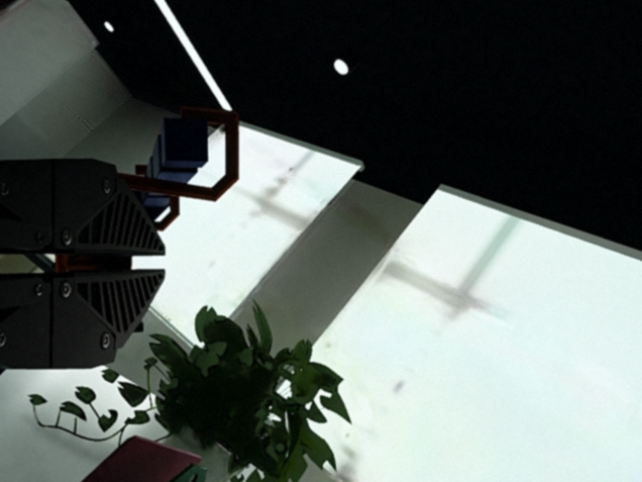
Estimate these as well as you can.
Measure the blue stand near (178, 160) to the surface at (237, 374), straight line. (in centimetres)
=> 72.7cm
So how far away from us is the potted green plant near (215, 390) in this picture in centimetres?
=> 83.6cm
What's the z-distance of the blue stand near (178, 160) from the camera in centimetres?
=> 19.7cm
What's the depth to the hook near (227, 115) in centimetres?
=> 22.2cm
I need to know which of the surface at (148, 209) and the surface at (69, 364) is farther from the camera.
=> the surface at (148, 209)
